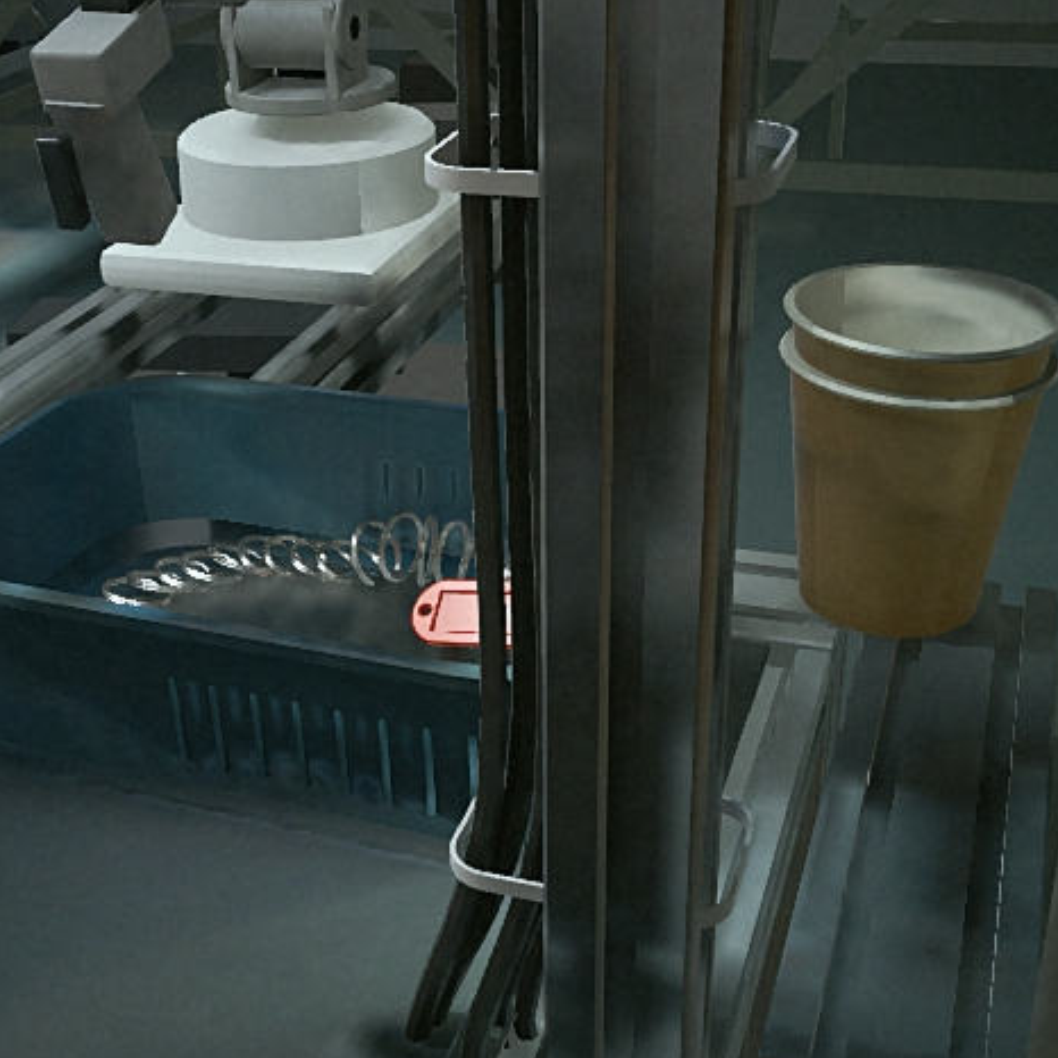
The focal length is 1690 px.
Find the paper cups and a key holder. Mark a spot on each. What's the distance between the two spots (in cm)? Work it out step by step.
Paper cups: pixel (895, 362), depth ≈ 49.4 cm
Key holder: pixel (244, 593), depth ≈ 57.1 cm
Difference in the image plane ≈ 21.0 cm
Depth difference = 57.1 − 49.4 = 7.7 cm
Straight-line distance = √(difference in the image plane² + depth difference²) = √(21.0² + 7.7²) = 22.4 cm
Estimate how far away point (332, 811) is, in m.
0.463
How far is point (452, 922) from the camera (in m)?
0.371
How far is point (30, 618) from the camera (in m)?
0.469
